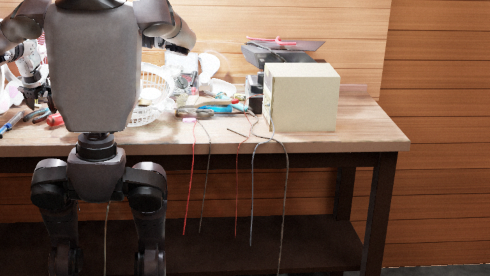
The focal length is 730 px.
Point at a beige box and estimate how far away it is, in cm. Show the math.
Pixel: (305, 94)
Endpoints: (262, 97), (338, 97)
Apparent span = 338 − 262 = 76 px
Real span ≈ 21.9 cm
Depth = focal length × real span ÷ apparent span = 730 × 21.9 ÷ 76 = 210.4 cm
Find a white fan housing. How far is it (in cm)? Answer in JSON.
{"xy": [141, 105], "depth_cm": 202.8}
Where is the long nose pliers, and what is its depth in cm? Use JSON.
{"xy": [37, 112], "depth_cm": 204.7}
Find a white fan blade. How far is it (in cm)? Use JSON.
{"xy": [208, 68], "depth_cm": 228.4}
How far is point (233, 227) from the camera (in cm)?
245.0
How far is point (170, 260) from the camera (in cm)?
224.4
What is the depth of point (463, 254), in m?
2.74
